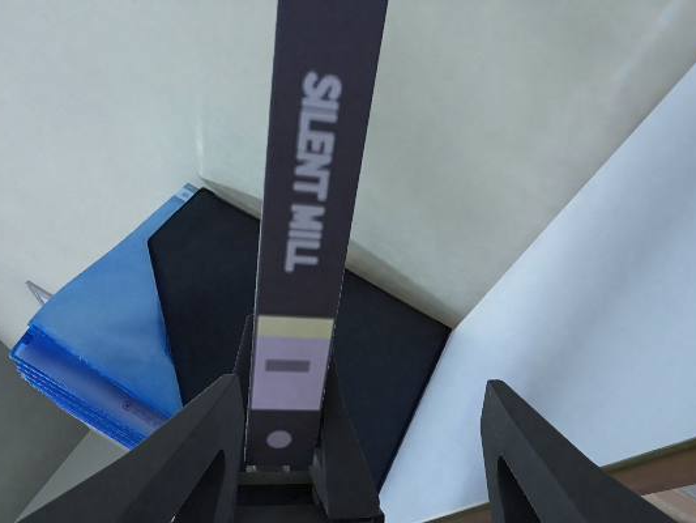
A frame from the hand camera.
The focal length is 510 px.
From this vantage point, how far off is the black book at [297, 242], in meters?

0.156

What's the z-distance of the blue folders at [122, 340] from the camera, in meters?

0.479

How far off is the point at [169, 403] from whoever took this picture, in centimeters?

46.9

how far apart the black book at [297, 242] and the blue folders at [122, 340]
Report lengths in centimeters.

38.4

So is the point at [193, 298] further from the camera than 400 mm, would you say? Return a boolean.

true

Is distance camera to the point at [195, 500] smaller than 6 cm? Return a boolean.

false

